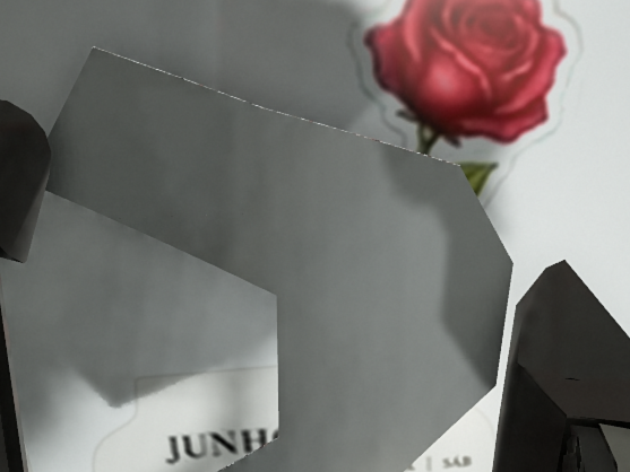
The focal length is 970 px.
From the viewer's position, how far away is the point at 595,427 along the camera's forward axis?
0.085 metres

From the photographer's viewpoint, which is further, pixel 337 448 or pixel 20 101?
pixel 20 101

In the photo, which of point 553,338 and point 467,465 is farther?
point 467,465

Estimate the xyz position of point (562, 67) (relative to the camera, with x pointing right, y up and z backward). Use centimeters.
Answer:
(3.5, 2.4, -14.1)

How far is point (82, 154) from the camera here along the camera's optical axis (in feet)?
0.327

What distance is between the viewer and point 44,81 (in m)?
0.139

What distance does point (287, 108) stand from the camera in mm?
142

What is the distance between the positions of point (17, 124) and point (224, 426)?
0.094 m

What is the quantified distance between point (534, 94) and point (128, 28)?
59 millimetres

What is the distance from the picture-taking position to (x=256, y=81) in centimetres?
14.0

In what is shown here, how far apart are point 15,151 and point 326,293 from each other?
41 mm

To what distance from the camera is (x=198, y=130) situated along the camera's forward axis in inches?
3.96

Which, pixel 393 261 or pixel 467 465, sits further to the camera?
pixel 467 465

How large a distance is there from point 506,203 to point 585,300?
0.049 meters

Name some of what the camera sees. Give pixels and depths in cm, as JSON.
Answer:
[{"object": "white paper offcut", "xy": [143, 146], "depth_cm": 10.0}]

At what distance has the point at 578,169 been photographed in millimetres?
148

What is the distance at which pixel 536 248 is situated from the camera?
15.4cm

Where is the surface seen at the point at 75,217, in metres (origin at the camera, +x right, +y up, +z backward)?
(-0.037, 0.003, -0.149)
